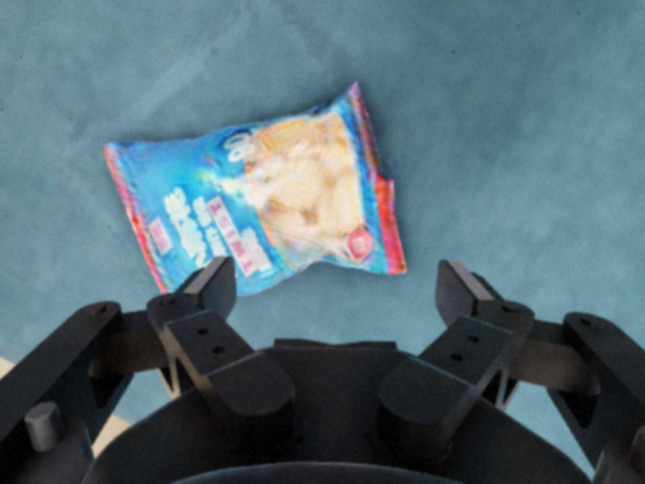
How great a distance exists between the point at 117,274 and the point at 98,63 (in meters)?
0.148

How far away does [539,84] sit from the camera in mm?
222

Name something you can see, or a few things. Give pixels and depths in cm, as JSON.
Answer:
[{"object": "blue snack bag", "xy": [218, 196], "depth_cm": 20.7}]

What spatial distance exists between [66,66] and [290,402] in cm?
27.6

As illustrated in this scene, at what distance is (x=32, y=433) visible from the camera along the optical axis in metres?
0.064

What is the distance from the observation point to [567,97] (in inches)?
8.78

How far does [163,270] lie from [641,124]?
1.069ft

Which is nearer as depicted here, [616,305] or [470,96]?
[470,96]

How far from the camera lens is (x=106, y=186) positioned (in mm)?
250

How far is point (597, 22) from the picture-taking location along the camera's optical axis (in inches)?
8.32

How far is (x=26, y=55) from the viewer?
8.99 inches

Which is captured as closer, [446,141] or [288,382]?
[288,382]

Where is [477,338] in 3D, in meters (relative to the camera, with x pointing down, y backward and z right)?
(0.022, -0.080, 0.035)

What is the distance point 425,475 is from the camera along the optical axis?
29 millimetres

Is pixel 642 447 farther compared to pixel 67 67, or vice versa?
pixel 67 67

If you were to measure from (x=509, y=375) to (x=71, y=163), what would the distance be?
0.947 feet

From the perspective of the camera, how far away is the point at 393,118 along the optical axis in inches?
9.07

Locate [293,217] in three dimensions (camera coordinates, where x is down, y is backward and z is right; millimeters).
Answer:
(-15, -211, -17)
